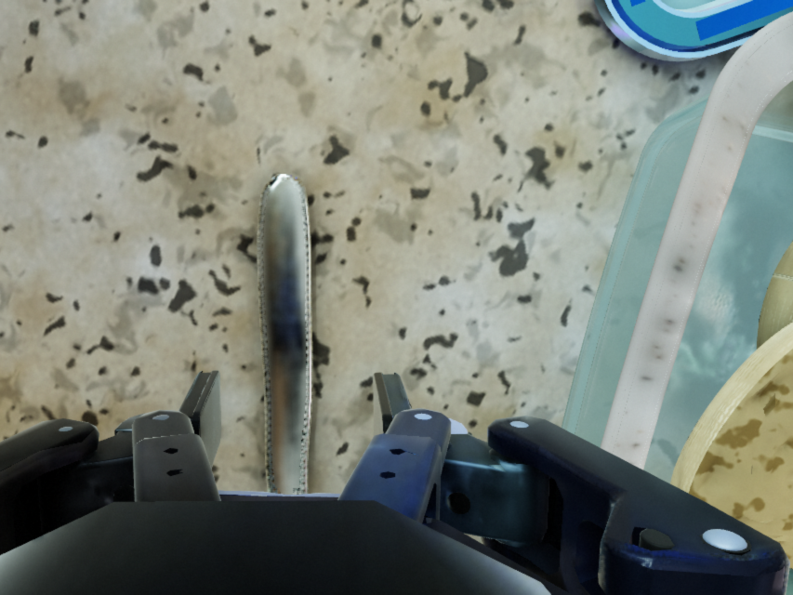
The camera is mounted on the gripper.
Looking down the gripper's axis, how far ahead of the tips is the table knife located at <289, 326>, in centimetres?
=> about 2.7 cm
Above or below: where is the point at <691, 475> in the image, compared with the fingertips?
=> below
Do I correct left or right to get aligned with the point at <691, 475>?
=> right
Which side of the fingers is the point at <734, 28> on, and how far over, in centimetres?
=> 12.4 cm right
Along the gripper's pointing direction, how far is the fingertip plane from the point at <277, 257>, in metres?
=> about 0.027 m
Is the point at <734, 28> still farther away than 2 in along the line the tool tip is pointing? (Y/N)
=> N
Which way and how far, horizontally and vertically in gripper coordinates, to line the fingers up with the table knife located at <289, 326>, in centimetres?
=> 0.4 cm left and 1.9 cm up
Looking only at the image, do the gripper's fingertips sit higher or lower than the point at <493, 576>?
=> higher
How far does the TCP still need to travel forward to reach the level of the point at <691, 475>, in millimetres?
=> about 7 mm
